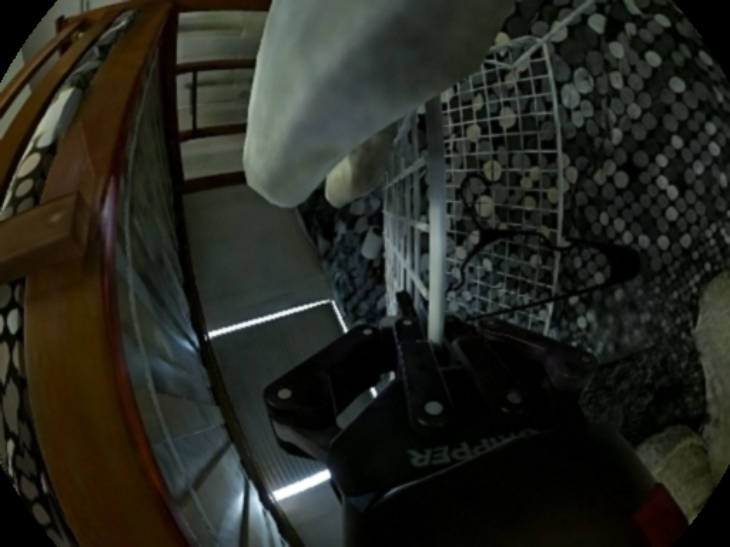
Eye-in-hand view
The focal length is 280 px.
Input: Operator question: is the black coat hanger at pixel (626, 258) on the right of the gripper?
(A) No
(B) Yes
Output: (B)
Input: how far ahead along the gripper direction is the black coat hanger
(A) 0.029 metres
(B) 0.061 metres
Output: (B)
Input: End effector frame, image vertical: up or down toward the black coat hanger?
(A) up
(B) down
Output: (A)
